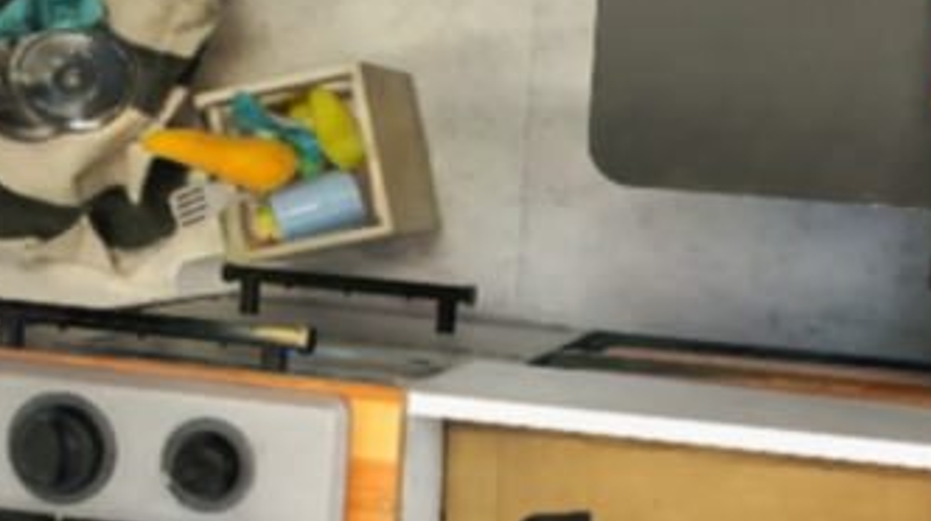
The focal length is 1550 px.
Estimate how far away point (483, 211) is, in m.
1.354
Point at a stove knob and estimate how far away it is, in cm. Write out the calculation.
Pixel: (77, 441)
Endpoints: (25, 414), (92, 481)
Size in pixels = sqrt((92 - 25)**2 + (481 - 414)**2) = 95 px
True size ~ 4.8 cm
Depth = focal length * true size / size in pixels = 1550 * 4.8 / 95 = 78.3 cm
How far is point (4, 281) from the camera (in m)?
1.407
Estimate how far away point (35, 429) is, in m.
0.785
